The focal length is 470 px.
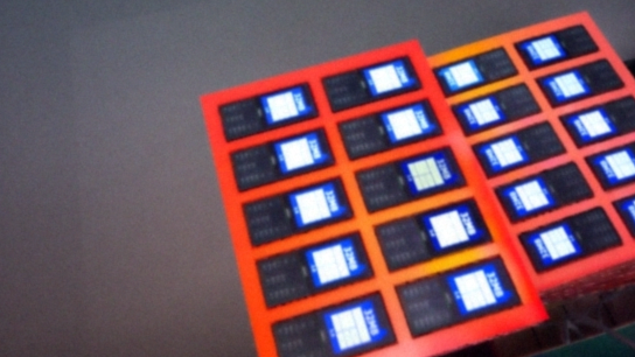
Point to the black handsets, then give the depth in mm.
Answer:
[333, 337], 532 mm

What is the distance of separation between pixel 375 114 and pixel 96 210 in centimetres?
119.3

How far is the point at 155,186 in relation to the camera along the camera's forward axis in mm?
1531

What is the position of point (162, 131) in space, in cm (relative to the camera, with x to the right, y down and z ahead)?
(-54.0, -16.5, 161.0)

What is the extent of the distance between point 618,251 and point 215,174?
1167 mm

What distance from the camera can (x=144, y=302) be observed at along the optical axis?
1.387m

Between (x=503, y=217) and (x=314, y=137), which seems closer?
(x=314, y=137)

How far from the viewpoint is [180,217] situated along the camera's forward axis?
4.879 feet

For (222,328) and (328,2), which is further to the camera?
(328,2)

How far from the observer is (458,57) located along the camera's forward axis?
31.27 inches

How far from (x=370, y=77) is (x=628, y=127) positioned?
423 mm

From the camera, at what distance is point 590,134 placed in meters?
0.732

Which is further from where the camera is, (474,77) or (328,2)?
(328,2)

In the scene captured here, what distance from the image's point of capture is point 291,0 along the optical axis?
1.824m

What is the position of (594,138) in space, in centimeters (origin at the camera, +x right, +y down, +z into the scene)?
(43.0, -6.3, 73.0)

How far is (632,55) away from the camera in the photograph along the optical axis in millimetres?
1685

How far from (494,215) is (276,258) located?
27.5 cm

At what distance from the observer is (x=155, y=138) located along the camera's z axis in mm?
1600
